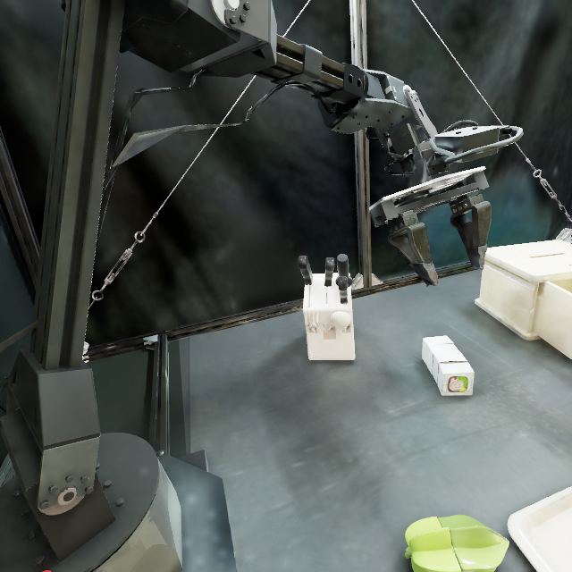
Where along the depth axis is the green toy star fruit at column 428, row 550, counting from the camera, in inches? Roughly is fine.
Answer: 10
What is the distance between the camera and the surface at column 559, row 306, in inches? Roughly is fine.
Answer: 20
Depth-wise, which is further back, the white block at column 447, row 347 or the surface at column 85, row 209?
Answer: white block at column 447, row 347
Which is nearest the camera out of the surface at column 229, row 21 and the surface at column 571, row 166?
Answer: surface at column 229, row 21
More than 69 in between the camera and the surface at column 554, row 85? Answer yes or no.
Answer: No.
